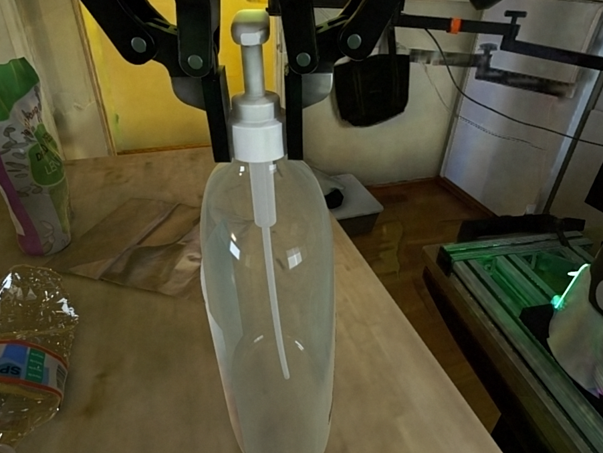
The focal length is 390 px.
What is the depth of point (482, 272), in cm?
59.8
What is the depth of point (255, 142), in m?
0.16
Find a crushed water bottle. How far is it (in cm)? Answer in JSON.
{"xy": [42, 322], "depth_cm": 36.1}
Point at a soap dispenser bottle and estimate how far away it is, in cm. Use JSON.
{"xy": [243, 217], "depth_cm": 15.9}
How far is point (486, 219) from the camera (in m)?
0.69
